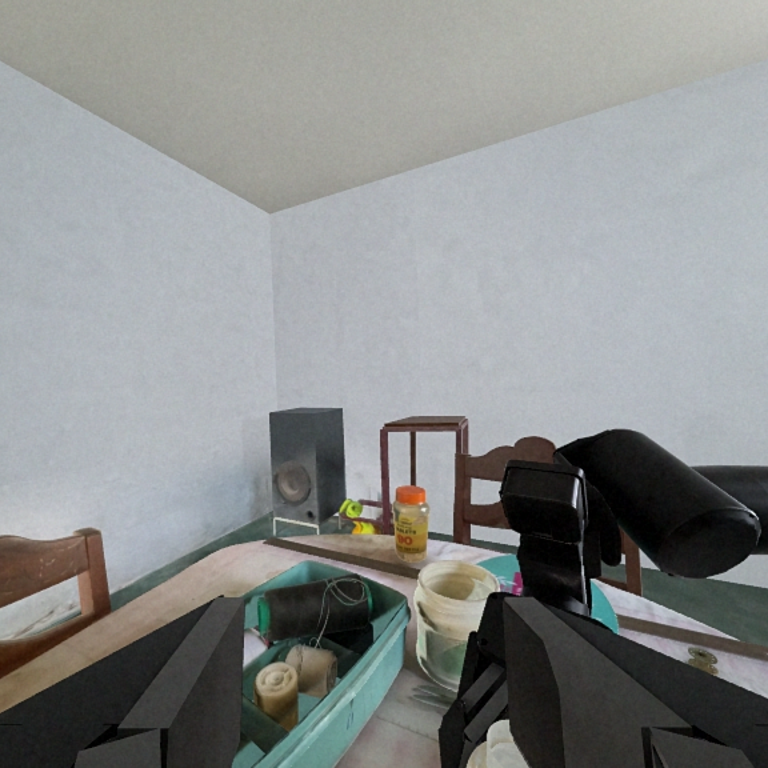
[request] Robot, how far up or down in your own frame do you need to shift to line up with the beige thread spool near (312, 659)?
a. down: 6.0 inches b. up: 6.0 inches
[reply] a.
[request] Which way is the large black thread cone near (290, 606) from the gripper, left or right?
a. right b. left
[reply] b.
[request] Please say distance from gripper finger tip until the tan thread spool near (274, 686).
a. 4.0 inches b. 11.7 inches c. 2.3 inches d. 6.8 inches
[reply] b.
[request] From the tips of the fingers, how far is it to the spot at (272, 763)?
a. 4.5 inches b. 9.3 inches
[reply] b.
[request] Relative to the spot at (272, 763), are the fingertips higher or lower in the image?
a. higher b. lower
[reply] a.
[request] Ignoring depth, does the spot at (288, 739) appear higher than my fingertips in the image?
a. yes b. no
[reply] b.
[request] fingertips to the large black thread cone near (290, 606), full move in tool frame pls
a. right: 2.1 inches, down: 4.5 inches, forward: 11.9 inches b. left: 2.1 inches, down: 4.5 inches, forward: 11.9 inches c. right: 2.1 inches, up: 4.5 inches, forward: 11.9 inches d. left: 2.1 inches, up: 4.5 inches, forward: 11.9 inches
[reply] b.
